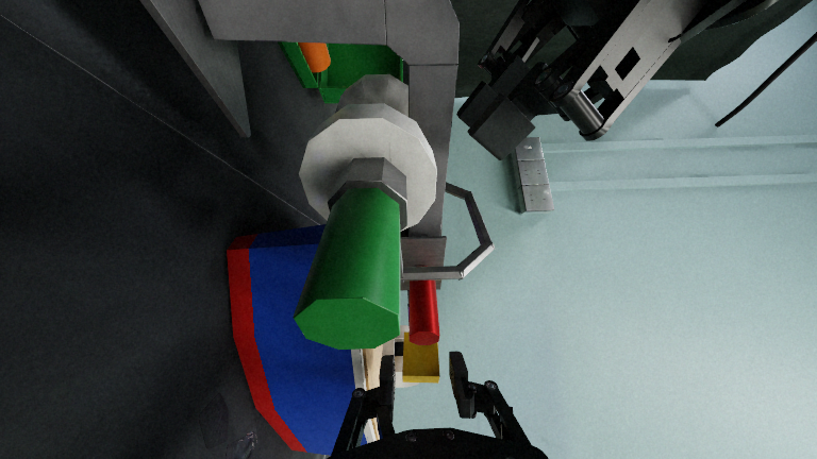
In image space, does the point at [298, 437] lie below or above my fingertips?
below
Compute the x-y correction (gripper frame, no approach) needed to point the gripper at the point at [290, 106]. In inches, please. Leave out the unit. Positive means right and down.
-5.0, -7.6
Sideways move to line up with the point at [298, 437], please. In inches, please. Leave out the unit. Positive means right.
-3.9
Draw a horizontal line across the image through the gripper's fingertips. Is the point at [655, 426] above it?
no
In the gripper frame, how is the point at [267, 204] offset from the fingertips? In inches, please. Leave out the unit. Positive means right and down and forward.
-4.8, -4.0, 2.4
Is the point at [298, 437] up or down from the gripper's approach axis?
down
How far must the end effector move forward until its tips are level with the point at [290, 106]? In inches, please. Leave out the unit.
5.0
